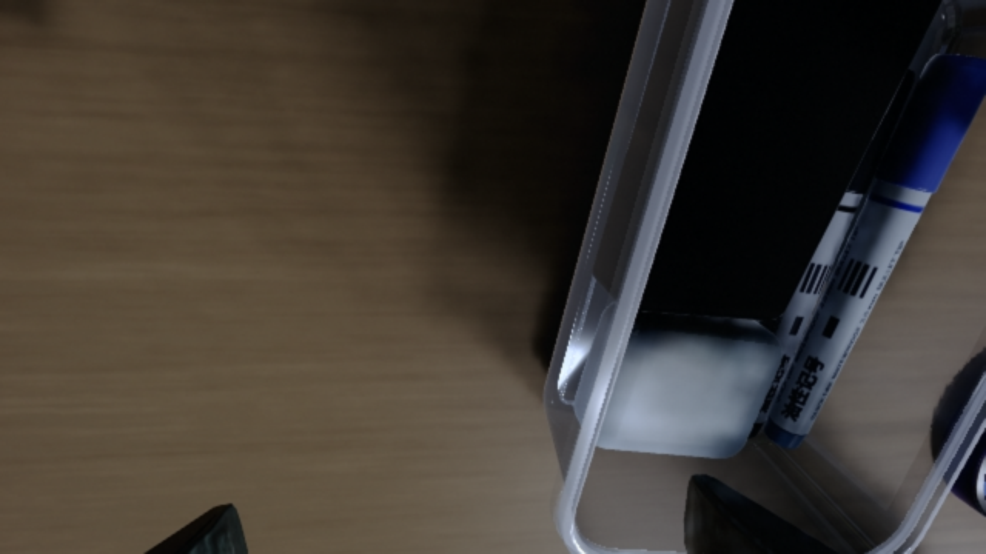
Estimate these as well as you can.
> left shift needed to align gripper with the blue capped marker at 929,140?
no
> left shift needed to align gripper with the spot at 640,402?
no
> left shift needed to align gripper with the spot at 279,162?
yes
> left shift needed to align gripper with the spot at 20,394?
yes
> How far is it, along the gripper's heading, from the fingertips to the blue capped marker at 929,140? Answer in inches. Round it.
4 inches
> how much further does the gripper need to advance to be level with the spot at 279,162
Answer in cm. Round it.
11 centimetres
